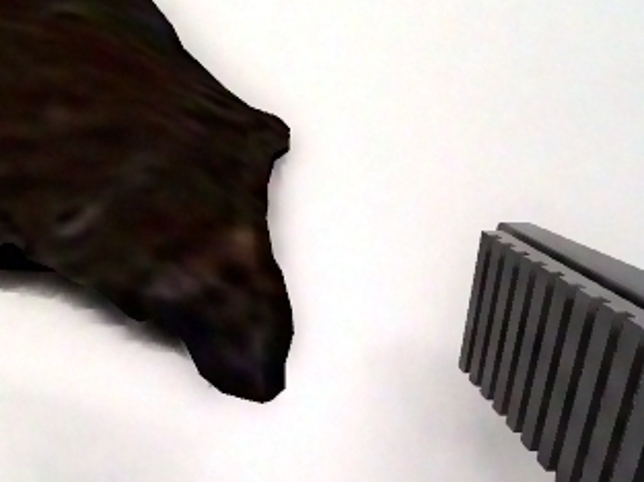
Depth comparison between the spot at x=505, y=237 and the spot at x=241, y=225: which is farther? the spot at x=241, y=225
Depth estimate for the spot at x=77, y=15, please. 0.146 meters
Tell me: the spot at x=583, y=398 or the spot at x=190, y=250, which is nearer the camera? the spot at x=583, y=398
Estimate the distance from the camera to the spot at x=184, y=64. 0.152 meters
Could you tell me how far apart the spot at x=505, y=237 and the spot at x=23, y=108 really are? 0.104 meters
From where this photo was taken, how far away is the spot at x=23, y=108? 0.135 meters
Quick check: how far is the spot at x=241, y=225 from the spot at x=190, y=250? 0.015 meters
